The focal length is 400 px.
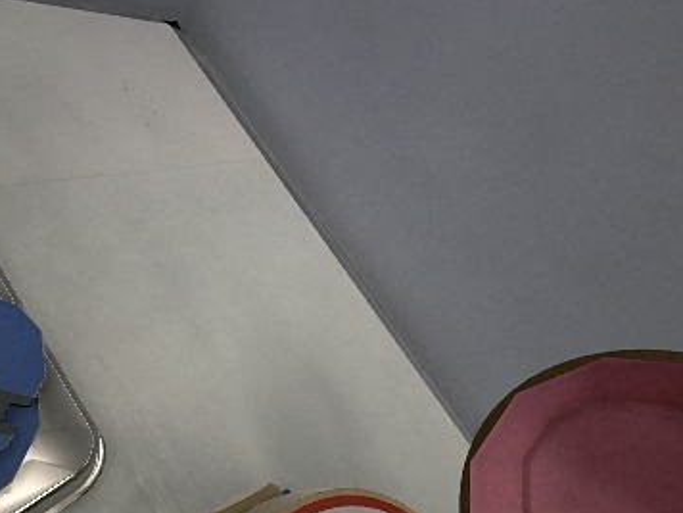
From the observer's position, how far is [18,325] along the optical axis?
230 millimetres

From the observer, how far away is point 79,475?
22.0 centimetres

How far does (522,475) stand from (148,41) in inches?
24.94

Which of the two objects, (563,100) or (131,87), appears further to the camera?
(131,87)

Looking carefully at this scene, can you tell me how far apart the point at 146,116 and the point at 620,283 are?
0.525m

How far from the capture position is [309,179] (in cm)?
56.4

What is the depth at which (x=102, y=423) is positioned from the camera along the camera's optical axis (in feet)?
0.904

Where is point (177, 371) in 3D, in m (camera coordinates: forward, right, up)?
(0.328, -0.139, -0.097)

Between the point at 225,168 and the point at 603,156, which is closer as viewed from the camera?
the point at 603,156

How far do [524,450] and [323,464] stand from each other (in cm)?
18.3

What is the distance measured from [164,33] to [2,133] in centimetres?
30.5

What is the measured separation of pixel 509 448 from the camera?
0.253 metres

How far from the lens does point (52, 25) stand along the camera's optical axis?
448 mm

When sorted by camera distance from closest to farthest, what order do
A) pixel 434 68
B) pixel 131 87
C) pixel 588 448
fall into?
pixel 588 448 → pixel 434 68 → pixel 131 87

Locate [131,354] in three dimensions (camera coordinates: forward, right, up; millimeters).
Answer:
(313, -171, -79)

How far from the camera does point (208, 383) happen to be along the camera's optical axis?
1.110 feet

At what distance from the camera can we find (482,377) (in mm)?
494

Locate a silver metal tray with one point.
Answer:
(41, 496)
